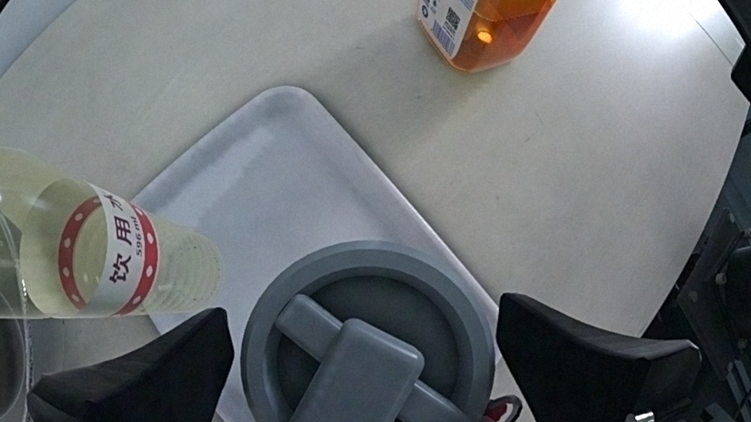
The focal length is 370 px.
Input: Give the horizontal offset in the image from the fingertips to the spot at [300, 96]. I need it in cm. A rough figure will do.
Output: Roughly 5cm left.
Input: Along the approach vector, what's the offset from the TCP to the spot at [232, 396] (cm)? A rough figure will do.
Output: Looks like 8cm.
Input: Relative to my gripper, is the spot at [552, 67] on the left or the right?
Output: Right, as far as I can tell.
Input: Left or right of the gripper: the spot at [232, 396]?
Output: I'm going with left.
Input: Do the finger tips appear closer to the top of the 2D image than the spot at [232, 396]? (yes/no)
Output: Yes.
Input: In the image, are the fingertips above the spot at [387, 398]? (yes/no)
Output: Yes.
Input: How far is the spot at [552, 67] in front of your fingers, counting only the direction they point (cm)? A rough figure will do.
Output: About 20cm, forward only.
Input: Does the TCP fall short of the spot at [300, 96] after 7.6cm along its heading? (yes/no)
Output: Yes
